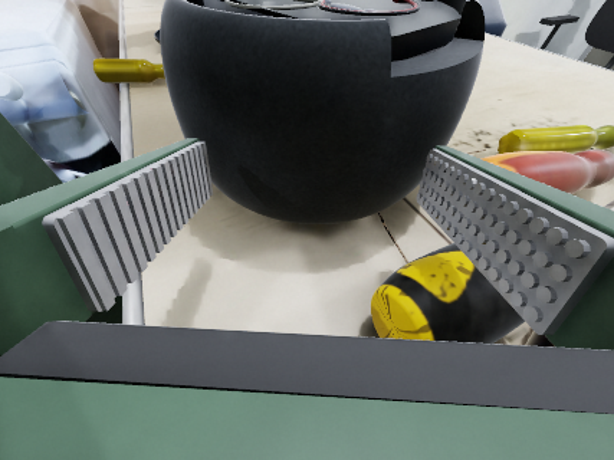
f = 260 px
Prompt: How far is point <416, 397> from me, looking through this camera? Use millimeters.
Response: 18 millimeters

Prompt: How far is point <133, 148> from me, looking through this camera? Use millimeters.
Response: 200 millimeters

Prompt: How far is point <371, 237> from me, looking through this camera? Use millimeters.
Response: 150 millimeters

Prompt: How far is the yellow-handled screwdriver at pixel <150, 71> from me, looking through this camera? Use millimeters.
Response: 271 millimeters

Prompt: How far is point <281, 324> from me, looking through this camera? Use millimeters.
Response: 116 millimeters

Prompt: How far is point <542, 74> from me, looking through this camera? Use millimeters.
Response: 334 millimeters

